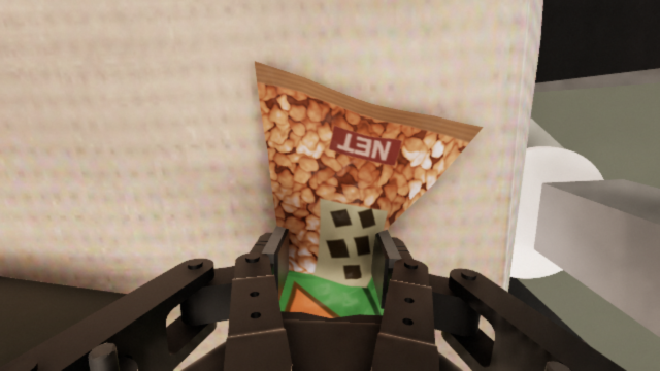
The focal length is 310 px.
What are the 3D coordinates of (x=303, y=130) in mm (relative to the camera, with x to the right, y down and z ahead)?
(-11, -24, 131)

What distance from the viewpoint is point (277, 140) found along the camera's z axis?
135 millimetres

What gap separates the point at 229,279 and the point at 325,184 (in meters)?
0.05

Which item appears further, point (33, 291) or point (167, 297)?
point (33, 291)

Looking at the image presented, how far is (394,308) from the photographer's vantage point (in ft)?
0.25

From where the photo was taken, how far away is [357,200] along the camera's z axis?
0.425 ft

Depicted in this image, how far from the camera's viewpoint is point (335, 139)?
0.13 meters

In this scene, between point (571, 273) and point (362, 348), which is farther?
point (571, 273)

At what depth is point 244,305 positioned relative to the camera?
76 mm

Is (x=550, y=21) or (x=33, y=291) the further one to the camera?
(x=550, y=21)

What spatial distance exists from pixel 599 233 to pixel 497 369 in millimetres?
350

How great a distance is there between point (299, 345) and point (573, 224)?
1.389 feet

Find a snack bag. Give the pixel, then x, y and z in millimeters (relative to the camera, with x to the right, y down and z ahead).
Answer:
(325,160), at (-2, -10, 127)

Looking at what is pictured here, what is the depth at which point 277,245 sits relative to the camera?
0.410 ft

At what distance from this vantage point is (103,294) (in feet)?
0.55

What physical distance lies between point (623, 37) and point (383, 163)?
26.0 cm

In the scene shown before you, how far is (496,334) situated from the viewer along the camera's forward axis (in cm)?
8.6

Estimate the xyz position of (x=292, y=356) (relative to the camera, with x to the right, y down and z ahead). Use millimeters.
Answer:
(-8, 38, 69)
